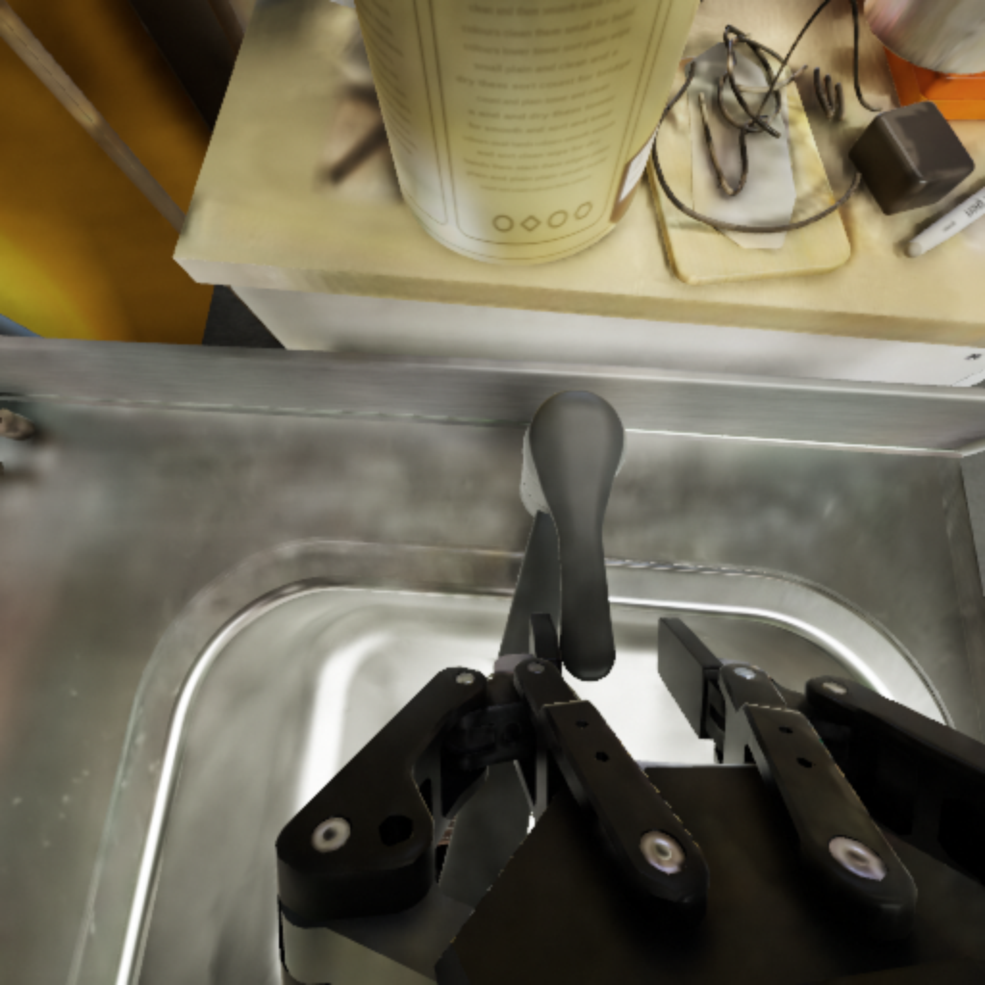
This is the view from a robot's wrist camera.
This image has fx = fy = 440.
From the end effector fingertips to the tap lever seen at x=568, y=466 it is 66mm.
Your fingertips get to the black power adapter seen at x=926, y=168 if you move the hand 231mm right, 247mm up and 159mm forward.
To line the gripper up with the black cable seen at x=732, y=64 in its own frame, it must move 335mm up.
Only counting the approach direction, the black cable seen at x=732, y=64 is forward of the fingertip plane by 190mm.
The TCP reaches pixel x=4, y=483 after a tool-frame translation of 366mm left, 46mm up and 118mm forward.
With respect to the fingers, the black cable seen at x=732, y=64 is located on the right.
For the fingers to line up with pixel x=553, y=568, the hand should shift 12mm left.
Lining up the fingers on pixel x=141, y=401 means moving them 285mm left and 101mm up.
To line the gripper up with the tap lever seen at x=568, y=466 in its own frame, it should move 11mm left and 63mm up.
